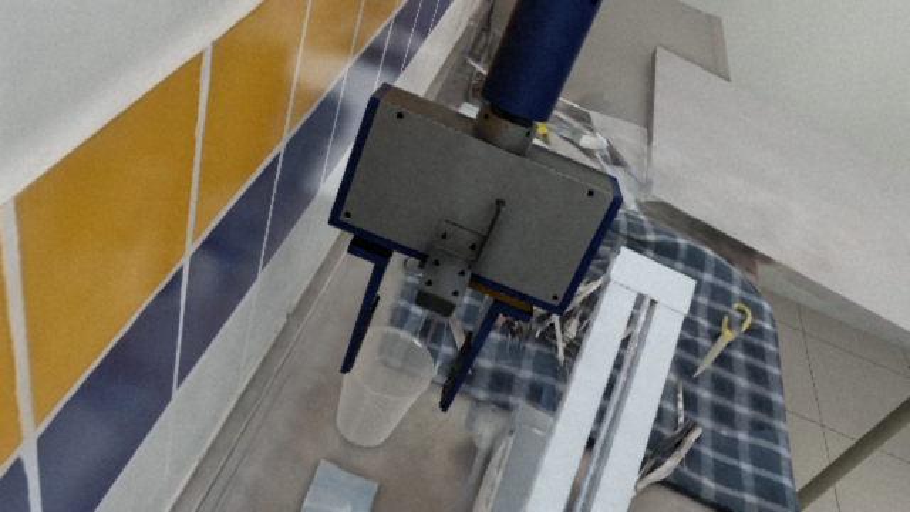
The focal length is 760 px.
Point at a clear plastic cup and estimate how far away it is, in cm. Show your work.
Location: (403, 377)
Opposite edges: (354, 443), (410, 333)
Size in the image = sqrt((410 - 354)**2 + (443 - 333)**2) = 123 px
Physical size ~ 10.1 cm
Depth = focal length * physical size / size in the image = 760 * 10.1 / 123 = 62.4 cm
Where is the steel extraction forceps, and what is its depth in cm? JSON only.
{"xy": [650, 478], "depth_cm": 68.9}
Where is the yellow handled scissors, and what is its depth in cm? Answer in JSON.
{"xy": [728, 333], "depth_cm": 88.6}
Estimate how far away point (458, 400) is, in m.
0.69
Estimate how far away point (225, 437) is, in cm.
52.7
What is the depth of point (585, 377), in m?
0.46
